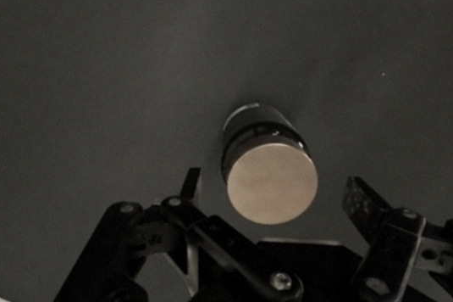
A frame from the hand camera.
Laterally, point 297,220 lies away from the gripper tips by five centimetres to the right.
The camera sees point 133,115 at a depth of twenty-six centimetres.
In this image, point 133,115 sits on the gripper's left.
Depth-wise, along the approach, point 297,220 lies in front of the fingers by ten centimetres.
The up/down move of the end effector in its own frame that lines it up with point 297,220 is ten centimetres down.
